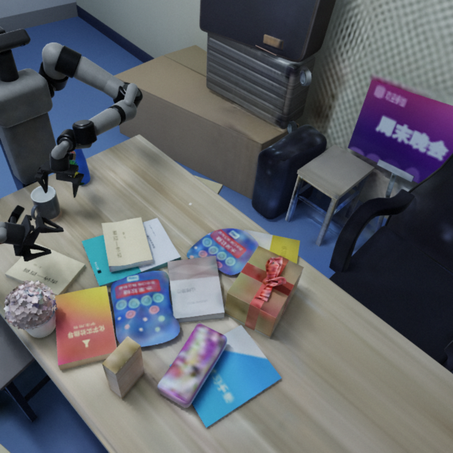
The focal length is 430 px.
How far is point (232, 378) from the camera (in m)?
1.18
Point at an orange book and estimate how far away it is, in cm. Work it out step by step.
Location: (81, 325)
Endpoints: (56, 332), (113, 323)
Apparent span = √((113 − 56)² + (332 − 323)²) = 58 px
Real span ≈ 15.5 cm
Distance from the camera = focal length × real span ÷ apparent span = 430 × 15.5 ÷ 58 = 114.9 cm
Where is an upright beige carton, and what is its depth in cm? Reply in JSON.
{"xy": [123, 376], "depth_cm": 105.3}
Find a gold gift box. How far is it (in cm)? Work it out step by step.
Location: (257, 294)
Endpoints: (243, 324), (280, 255)
Apparent span = √((280 − 243)² + (324 − 255)²) = 78 px
Real span ≈ 23.8 cm
Distance from the camera = focal length × real span ÷ apparent span = 430 × 23.8 ÷ 78 = 131.2 cm
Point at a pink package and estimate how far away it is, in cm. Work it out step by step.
Location: (194, 370)
Endpoints: (170, 399), (214, 329)
Apparent span = √((214 − 170)² + (399 − 329)²) = 83 px
Real span ≈ 21.6 cm
Distance from the camera = focal length × real span ÷ apparent span = 430 × 21.6 ÷ 83 = 111.9 cm
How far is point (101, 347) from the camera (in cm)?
118.1
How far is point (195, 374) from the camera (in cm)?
112.4
